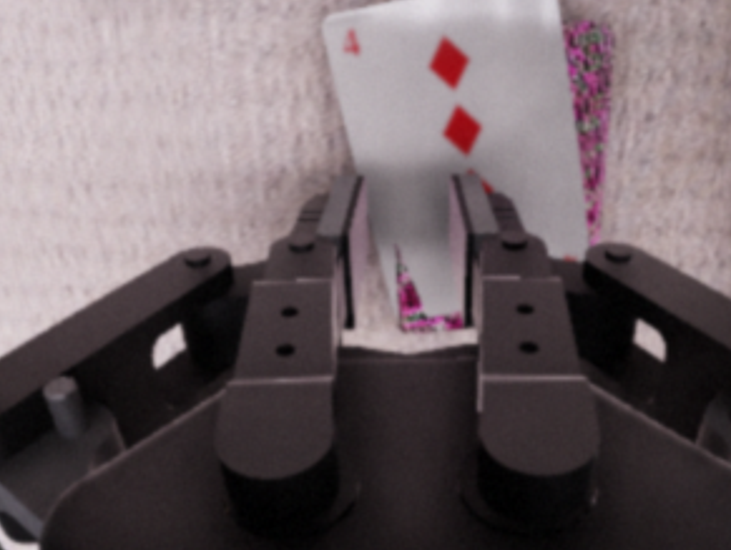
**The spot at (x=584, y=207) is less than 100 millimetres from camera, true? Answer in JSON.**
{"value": false}

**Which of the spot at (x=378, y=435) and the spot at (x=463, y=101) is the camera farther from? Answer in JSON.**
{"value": "spot at (x=463, y=101)"}

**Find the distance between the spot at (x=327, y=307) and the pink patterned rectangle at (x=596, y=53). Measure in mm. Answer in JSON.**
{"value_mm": 102}

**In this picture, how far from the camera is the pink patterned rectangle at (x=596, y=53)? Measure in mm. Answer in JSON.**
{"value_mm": 143}

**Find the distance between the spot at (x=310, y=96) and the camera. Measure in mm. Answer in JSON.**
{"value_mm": 156}

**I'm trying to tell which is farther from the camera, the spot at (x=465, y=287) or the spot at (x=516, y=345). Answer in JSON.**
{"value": "spot at (x=465, y=287)"}

